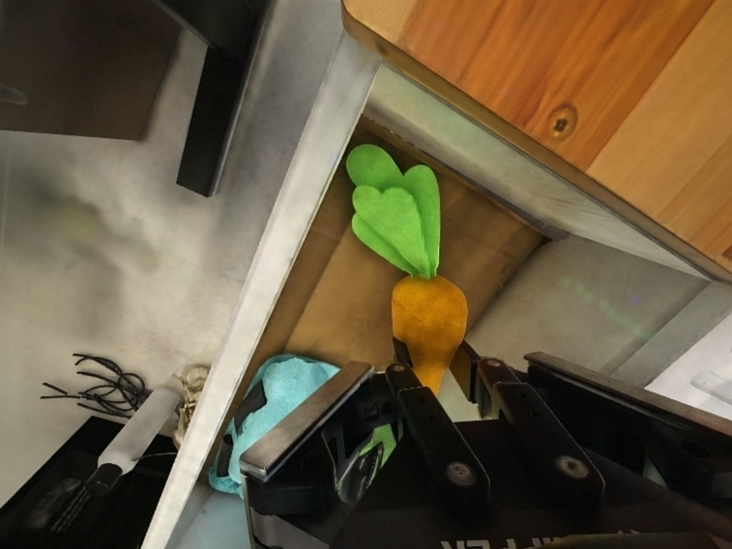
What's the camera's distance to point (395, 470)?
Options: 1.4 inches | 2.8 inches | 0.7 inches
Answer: 2.8 inches
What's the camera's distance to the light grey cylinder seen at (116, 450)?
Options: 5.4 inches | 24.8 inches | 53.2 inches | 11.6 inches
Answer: 24.8 inches
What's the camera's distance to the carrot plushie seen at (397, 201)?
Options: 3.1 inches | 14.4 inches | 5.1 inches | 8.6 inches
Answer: 5.1 inches
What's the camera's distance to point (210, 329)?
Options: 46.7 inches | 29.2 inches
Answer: 29.2 inches
